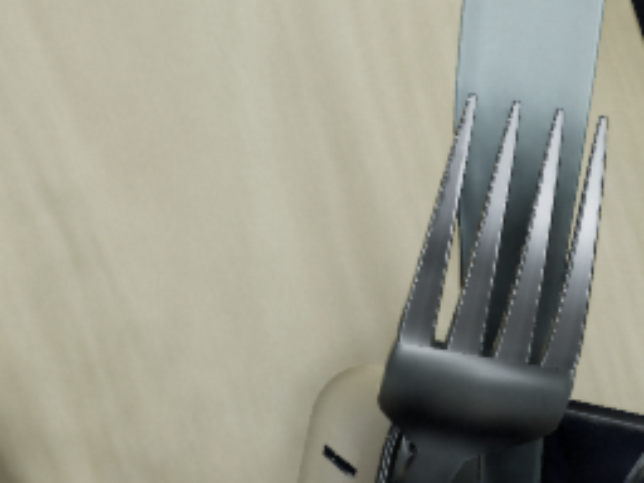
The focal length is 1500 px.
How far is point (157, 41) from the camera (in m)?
0.342
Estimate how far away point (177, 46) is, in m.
0.343
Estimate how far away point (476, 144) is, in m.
0.207
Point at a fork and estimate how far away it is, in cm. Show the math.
Position in the image: (421, 388)
Edge pixels: (385, 364), (562, 413)
Apparent span = √((562 − 385)² + (413 − 364)²) = 184 px
Actual span ≈ 2.8 cm
Depth = focal length × actual span ÷ apparent span = 1500 × 2.8 ÷ 184 = 22.8 cm
